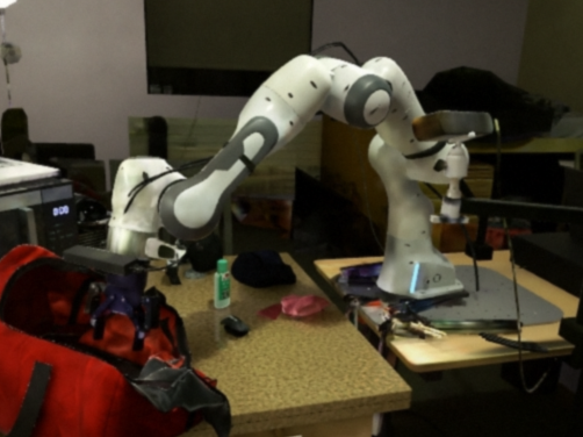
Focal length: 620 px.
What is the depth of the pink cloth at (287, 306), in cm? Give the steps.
Physical size ~ 16.5 cm
Opposite edges: (257, 311), (327, 300)
Apparent size = sqrt((327 - 257)**2 + (311 - 300)**2) = 71 px
Distance from the camera = focal length * physical size / apparent size = 620 * 16.5 / 71 = 144.1 cm
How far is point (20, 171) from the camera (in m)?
1.311
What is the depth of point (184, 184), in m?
1.024
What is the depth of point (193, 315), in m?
1.426
